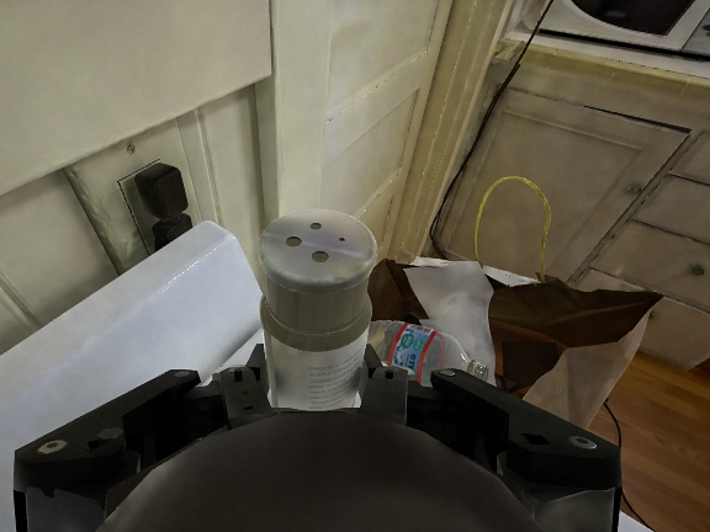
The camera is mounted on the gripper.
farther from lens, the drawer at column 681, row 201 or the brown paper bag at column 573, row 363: The drawer
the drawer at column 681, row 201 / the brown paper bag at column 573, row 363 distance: 104.1 centimetres
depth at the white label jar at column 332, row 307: 11.6 centimetres
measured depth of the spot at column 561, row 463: 8.7 centimetres
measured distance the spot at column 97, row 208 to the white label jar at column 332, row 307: 19.1 centimetres
